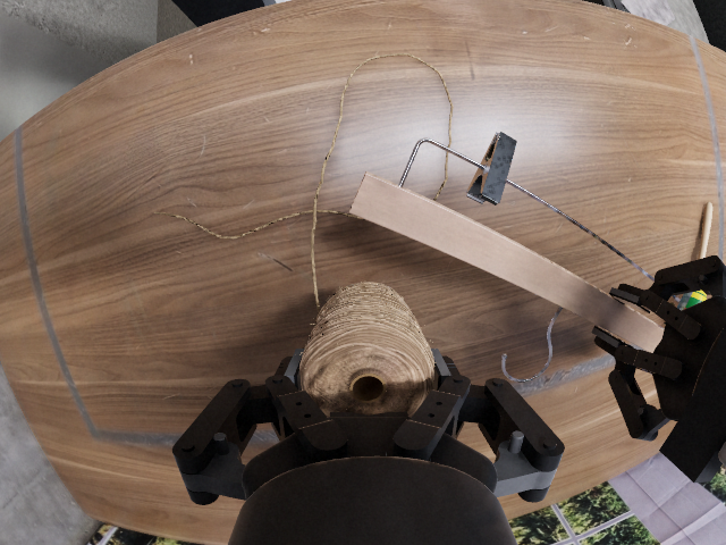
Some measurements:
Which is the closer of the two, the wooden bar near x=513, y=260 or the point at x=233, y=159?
the wooden bar near x=513, y=260

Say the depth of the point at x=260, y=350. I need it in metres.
0.334 m

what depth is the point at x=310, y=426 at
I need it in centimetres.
10.4 cm

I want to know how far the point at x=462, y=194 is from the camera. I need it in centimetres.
30.6 cm

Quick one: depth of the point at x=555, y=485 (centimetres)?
39.0 cm

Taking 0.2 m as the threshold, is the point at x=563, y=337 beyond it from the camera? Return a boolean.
true

